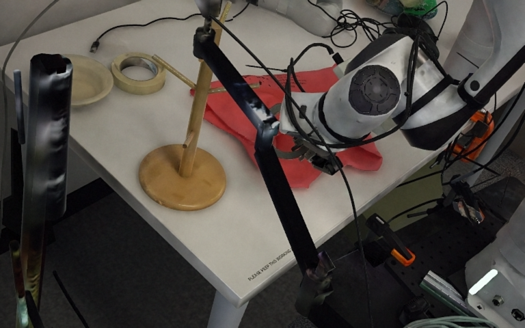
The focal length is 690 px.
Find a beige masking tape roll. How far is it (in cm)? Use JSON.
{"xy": [134, 57], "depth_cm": 149.3}
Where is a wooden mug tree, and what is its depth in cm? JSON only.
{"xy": [192, 186], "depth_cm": 127.9}
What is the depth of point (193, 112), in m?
1.182
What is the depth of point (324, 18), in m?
1.708
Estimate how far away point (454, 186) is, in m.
1.394
